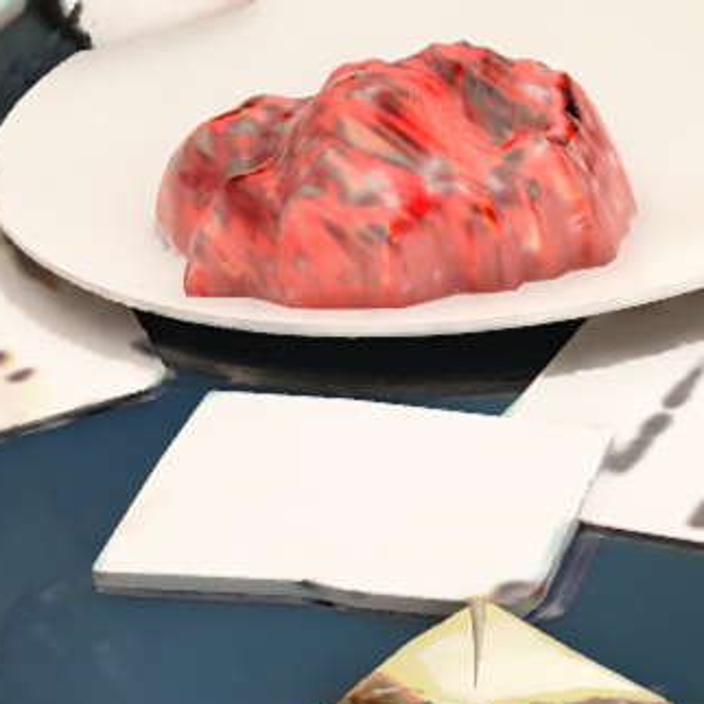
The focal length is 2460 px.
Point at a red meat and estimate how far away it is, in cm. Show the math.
Location: (501, 141)
Endpoints: (168, 240), (609, 133)
Size in the image = √((609 - 168)² + (240 - 133)²) = 454 px
Physical size ≈ 11.0 cm
Distance = focal length · physical size / size in the image = 2460 · 11.0 / 454 = 59.6 cm
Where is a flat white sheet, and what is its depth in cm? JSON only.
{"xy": [33, 339], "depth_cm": 59.9}
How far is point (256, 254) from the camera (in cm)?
56.9
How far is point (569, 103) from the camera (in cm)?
58.5
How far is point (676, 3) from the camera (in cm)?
70.5
